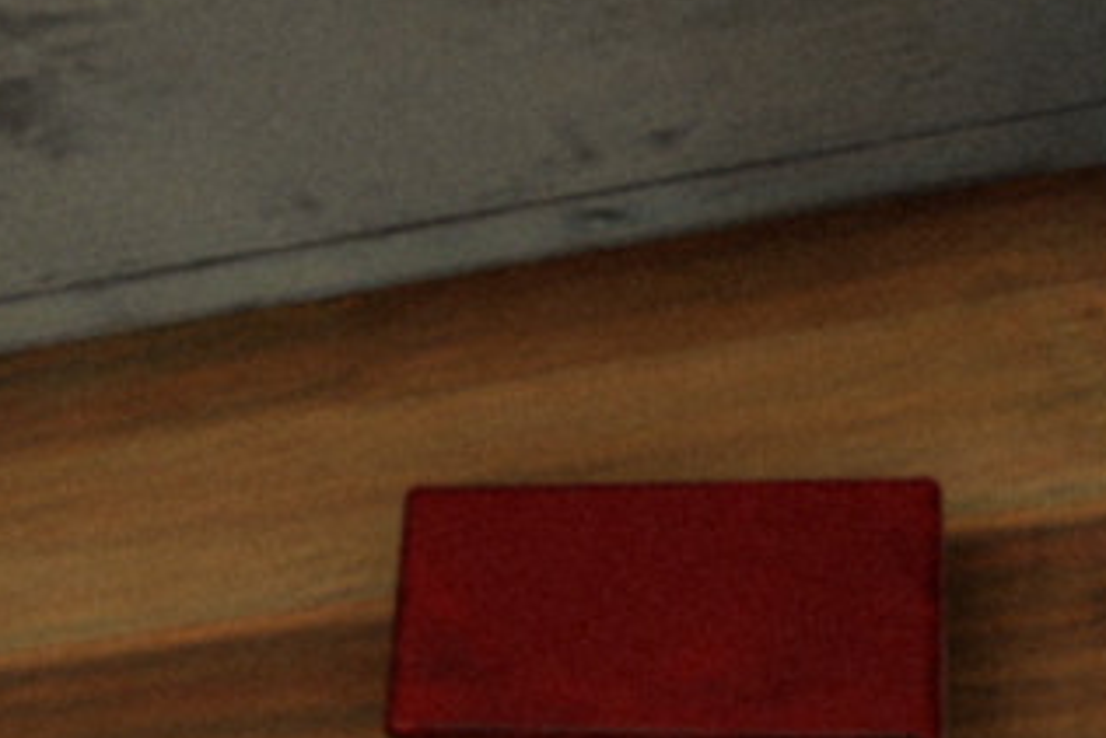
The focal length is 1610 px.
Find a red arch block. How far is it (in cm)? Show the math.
Location: (603, 634)
Edge pixels: (392, 633), (945, 633)
Size in the image = 945 - 392 = 553 px
Real size ≈ 6.0 cm
Distance from the camera = focal length * real size / size in the image = 1610 * 6.0 / 553 = 17.5 cm
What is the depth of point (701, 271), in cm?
21.7
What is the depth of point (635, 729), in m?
0.171
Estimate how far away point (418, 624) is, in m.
0.180
